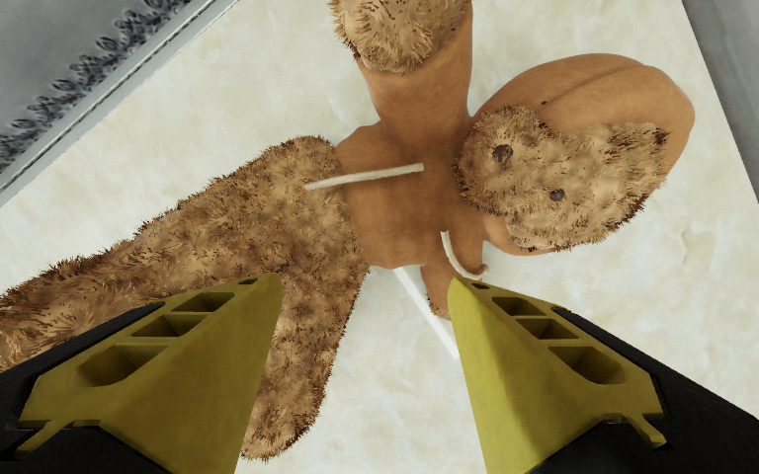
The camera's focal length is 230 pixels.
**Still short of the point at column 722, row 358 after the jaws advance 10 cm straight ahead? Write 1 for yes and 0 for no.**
0

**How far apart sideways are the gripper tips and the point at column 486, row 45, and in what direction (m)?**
0.090 m right

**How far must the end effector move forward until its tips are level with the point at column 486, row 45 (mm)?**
154 mm

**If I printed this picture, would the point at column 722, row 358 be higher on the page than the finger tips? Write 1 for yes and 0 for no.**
0

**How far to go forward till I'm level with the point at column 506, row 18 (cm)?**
16.0 cm

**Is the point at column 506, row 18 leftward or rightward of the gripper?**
Right

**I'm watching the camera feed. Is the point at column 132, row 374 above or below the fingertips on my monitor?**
Below

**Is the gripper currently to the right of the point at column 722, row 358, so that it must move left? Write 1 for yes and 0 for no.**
0

